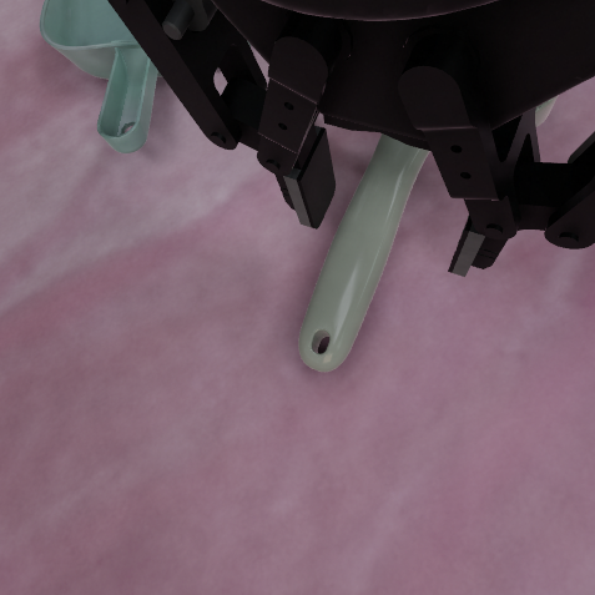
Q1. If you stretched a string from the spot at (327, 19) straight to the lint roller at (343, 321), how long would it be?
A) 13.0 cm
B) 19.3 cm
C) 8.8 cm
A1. A) 13.0 cm

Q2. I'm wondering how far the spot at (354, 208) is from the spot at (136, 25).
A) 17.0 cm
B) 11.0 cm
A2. B) 11.0 cm

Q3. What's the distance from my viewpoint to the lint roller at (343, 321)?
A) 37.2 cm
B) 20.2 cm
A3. B) 20.2 cm

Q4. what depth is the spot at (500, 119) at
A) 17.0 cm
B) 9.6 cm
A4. B) 9.6 cm

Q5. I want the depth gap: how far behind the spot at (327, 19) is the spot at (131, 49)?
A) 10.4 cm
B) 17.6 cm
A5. B) 17.6 cm

